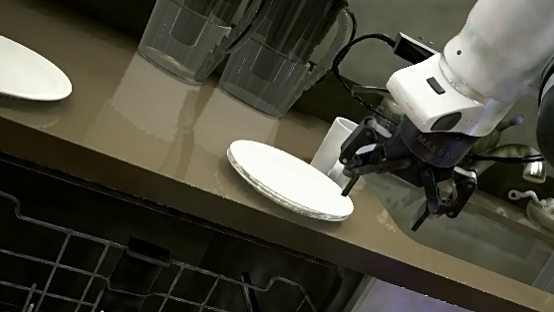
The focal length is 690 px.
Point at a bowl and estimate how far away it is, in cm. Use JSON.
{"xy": [552, 225], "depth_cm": 170.9}
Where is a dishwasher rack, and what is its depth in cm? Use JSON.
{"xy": [129, 283], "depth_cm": 102.6}
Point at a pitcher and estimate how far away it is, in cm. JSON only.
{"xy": [193, 44], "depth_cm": 125.1}
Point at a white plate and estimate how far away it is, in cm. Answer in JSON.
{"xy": [20, 68], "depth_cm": 90.8}
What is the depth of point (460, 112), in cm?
64.4
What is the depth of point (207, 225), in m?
0.94
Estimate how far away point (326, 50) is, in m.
1.51
